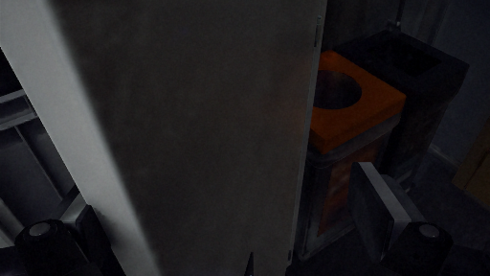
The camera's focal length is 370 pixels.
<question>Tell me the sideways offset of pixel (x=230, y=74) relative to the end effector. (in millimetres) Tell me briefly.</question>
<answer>Best guess: 5 mm left.</answer>
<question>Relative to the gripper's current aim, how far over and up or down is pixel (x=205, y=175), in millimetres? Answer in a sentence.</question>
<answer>It needs 15 mm left and 10 mm down.</answer>
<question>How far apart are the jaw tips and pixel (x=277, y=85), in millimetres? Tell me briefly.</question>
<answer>Something like 190 mm.</answer>
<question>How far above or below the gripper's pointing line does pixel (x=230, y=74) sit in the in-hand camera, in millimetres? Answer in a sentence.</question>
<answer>Nudge it 28 mm up.</answer>
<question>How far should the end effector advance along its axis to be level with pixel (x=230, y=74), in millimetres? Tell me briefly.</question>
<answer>39 mm.</answer>
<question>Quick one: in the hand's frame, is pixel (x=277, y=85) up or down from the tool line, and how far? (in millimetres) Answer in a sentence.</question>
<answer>You'd move 22 mm down.</answer>
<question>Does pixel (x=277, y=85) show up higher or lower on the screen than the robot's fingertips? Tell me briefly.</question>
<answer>Pixel (x=277, y=85) is higher in the picture.</answer>
